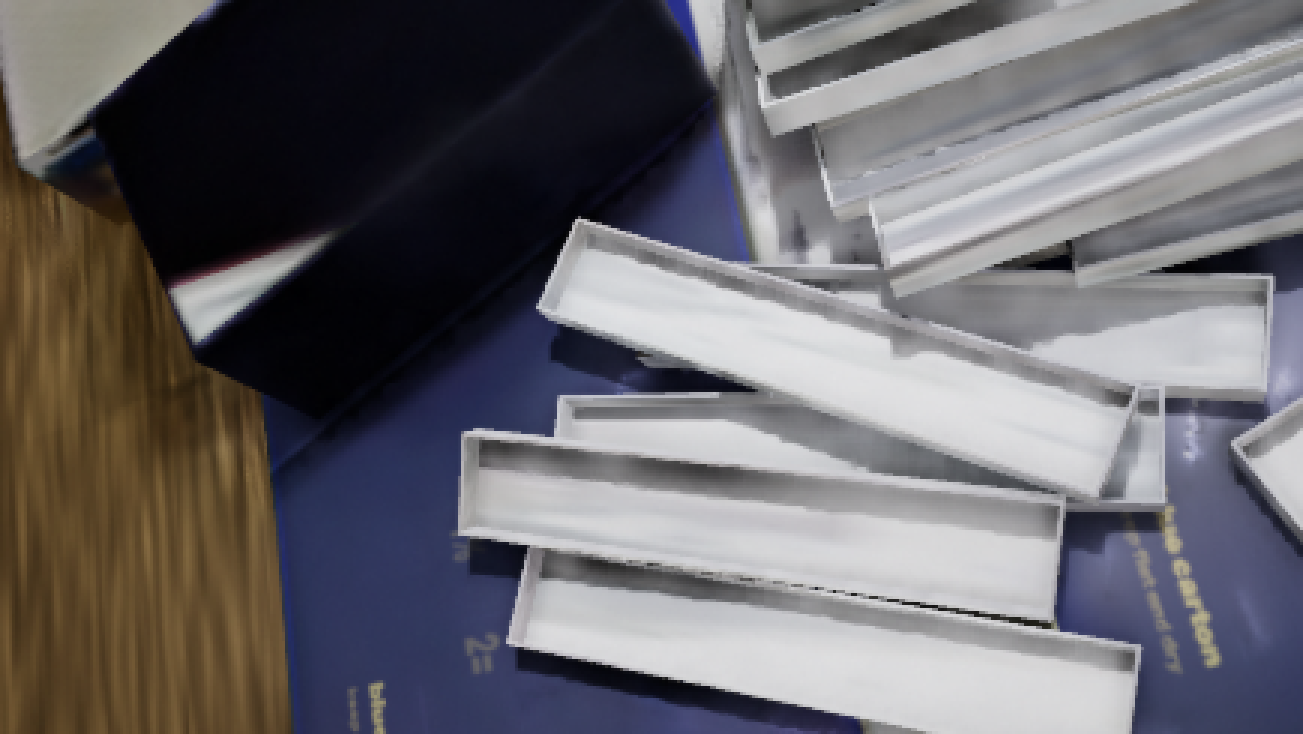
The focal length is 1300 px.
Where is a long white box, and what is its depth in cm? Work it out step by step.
Position in the image: (780, 334)
Edges: (557, 257), (1122, 446)
Apparent size = √((1122 − 557)² + (446 − 257)²) = 596 px
Actual size ≈ 30.6 cm
Depth = focal length × actual size / apparent size = 1300 × 30.6 / 596 = 66.7 cm
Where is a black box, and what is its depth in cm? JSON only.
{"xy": [232, 175], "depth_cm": 69.8}
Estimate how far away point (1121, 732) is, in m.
0.568
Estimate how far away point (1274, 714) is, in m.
0.550
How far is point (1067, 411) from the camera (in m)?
0.594
